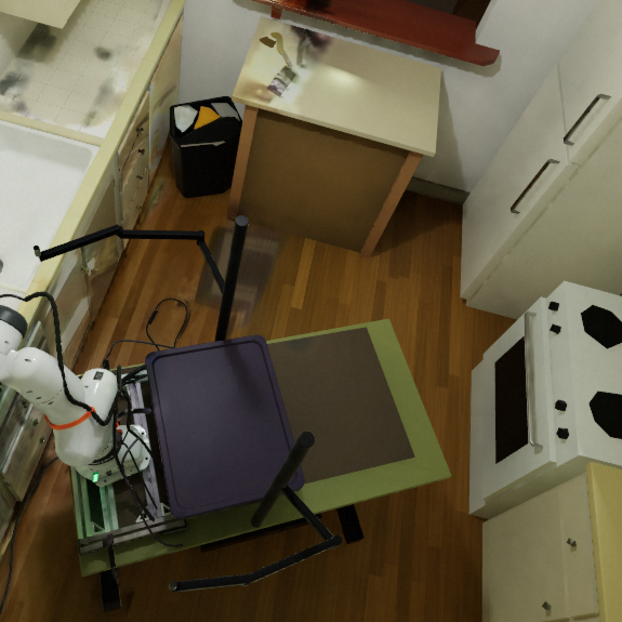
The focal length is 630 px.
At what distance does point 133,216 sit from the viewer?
3209mm

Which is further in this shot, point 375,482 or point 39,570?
point 39,570

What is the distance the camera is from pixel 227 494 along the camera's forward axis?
5.889 feet

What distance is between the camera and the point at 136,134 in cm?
278.0

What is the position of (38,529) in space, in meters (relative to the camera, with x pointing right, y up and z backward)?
(-1.113, -0.890, -2.573)

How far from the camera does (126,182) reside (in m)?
2.810

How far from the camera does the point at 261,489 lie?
1.822 meters

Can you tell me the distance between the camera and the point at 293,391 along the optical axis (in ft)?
7.150

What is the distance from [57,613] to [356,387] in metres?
1.460

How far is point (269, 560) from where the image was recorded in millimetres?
2720

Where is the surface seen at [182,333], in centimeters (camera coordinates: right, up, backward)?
(-64.9, -11.3, -315.1)

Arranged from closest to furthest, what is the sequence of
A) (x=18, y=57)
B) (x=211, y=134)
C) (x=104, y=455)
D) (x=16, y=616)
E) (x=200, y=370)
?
(x=104, y=455) → (x=200, y=370) → (x=16, y=616) → (x=18, y=57) → (x=211, y=134)

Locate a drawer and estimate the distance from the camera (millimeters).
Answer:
(121, 155), 2610 millimeters

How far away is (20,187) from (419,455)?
6.129 feet

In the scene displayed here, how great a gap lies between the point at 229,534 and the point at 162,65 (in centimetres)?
220.1

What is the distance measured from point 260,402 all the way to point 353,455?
38.7 cm

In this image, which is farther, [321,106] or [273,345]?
[321,106]

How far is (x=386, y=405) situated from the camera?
2227mm
